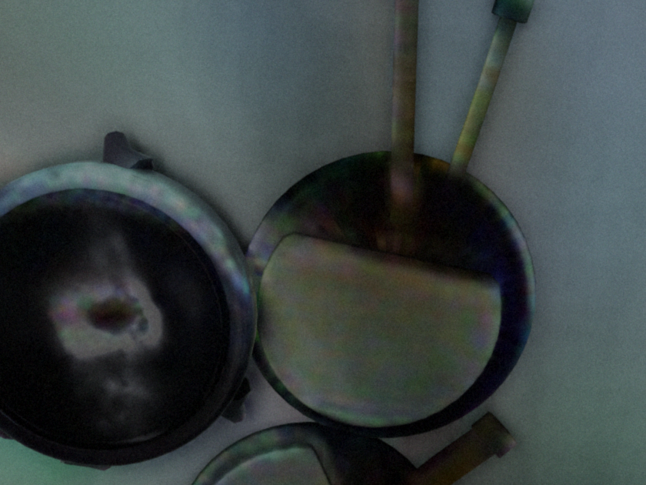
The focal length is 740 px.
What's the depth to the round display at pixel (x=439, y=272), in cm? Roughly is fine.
11
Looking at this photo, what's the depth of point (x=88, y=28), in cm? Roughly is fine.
10
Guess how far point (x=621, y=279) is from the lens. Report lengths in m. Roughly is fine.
0.11
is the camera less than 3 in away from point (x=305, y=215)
No
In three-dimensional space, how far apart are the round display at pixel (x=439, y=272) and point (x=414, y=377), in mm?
17
